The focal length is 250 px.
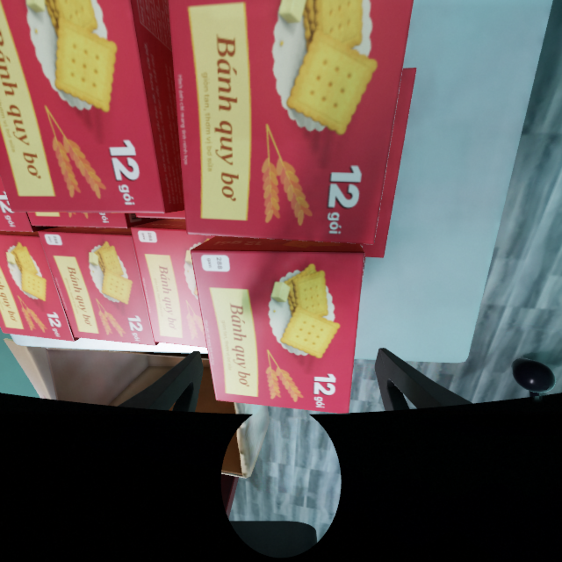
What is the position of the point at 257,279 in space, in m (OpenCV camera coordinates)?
(-0.013, -0.001, 0.135)

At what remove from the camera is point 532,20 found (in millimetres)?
209

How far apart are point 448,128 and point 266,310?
258mm

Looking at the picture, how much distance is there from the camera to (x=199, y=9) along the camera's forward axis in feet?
0.32

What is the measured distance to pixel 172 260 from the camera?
20.6 centimetres

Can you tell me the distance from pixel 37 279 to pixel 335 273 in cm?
28.3

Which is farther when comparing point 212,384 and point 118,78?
point 212,384

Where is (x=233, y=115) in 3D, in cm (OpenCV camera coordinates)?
(-2.0, -7.0, 10.7)

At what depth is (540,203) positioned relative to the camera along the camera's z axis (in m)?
0.94

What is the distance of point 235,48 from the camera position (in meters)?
0.10

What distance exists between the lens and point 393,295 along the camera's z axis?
312mm

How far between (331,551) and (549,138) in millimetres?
1359

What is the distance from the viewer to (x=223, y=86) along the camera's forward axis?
10.4 cm

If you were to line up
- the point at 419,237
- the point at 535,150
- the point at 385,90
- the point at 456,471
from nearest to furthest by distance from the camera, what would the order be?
the point at 456,471
the point at 385,90
the point at 419,237
the point at 535,150

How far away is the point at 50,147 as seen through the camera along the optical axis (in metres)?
0.12

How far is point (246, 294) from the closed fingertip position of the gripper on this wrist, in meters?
0.04

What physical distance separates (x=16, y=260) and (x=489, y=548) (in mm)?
344

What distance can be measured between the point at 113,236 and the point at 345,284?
7.60 inches

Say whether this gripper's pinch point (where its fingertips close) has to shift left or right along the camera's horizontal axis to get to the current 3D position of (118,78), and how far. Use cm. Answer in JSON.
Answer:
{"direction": "left", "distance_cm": 7.5}

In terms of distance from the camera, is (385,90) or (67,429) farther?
(385,90)

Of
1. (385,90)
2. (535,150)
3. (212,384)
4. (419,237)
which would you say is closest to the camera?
(385,90)

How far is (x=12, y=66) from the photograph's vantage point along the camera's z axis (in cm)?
11.4

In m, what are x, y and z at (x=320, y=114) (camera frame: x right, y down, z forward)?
(0.016, -0.067, 0.102)

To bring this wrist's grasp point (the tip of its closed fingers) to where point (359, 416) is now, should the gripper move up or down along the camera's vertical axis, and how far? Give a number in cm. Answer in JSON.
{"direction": "up", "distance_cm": 3.2}

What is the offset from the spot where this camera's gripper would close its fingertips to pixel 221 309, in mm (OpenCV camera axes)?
(-38, -23, 17)

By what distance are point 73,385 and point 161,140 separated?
2.413 feet
